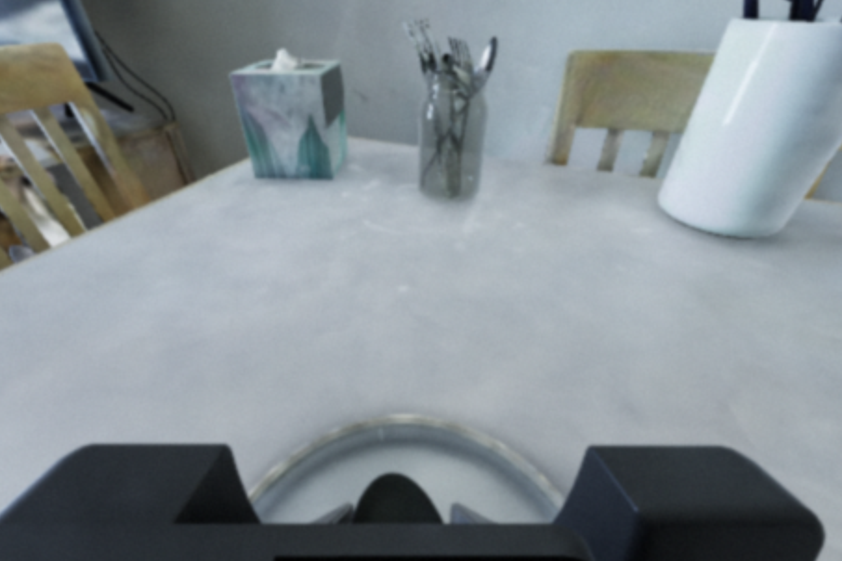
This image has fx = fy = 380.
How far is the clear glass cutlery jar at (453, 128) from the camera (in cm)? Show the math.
Actual size ≈ 13.2 cm
Opposite edges: (446, 202), (458, 76)
Apparent size = √((458 - 446)² + (202 - 76)²) = 127 px
Distance = focal length × actual size / apparent size = 380 × 13.2 / 127 = 39.5 cm
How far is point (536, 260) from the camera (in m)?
0.355
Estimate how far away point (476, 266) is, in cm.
34.8
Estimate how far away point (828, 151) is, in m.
0.326
